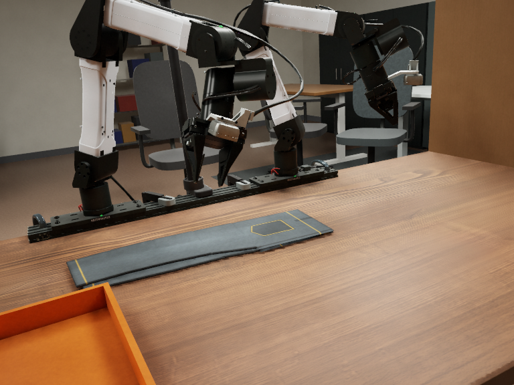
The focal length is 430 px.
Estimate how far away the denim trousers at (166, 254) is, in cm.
80.4
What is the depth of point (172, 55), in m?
1.02
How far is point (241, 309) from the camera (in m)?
0.61
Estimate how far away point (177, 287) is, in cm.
68.3
